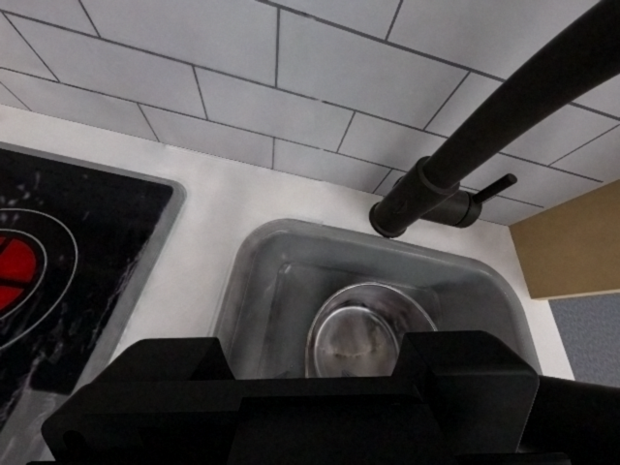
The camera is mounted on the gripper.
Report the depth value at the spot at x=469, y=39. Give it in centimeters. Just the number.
10
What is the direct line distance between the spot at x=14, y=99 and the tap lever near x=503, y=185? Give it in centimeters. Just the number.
36
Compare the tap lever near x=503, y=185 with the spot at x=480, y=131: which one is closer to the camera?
spot at x=480, y=131
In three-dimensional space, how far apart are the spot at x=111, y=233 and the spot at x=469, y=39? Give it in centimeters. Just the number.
23
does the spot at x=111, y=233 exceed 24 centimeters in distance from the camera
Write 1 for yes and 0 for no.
0
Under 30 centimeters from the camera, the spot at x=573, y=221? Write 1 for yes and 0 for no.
1
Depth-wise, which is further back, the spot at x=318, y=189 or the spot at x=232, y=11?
spot at x=318, y=189
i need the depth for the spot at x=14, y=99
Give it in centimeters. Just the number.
17
